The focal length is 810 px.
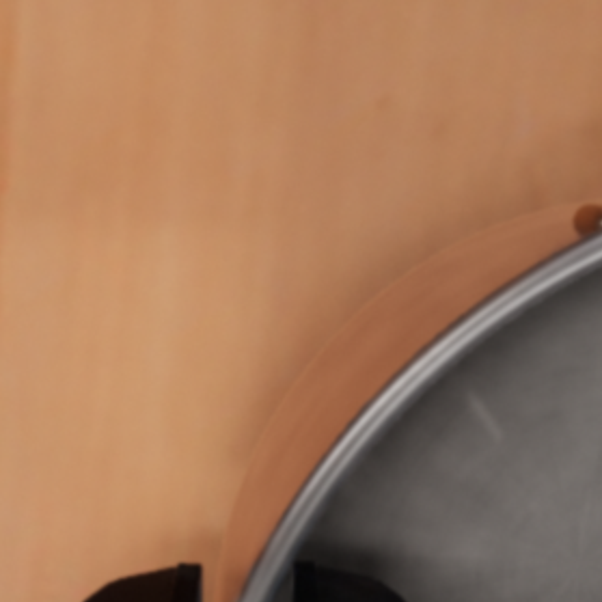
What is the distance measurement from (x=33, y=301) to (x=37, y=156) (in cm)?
1.7

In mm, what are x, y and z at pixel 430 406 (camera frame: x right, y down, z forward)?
(14, 12, 92)

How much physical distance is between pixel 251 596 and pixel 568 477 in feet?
0.173

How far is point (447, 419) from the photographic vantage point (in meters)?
0.093

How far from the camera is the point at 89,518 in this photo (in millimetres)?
104

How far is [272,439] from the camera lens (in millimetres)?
81

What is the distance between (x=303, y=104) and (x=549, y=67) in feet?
0.103

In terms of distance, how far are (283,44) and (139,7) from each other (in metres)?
0.017

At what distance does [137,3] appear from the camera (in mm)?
90

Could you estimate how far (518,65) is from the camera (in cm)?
9.9

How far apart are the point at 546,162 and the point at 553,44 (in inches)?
0.58

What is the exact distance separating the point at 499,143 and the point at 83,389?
0.197ft

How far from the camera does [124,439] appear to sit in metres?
0.102

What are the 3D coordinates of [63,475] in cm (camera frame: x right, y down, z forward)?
(-2.9, 2.2, 10.2)

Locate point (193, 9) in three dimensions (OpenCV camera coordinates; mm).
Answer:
(-12, -34, 91)

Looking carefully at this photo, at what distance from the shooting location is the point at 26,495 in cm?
10.2

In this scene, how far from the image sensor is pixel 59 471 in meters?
0.102

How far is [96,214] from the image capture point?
0.312 feet
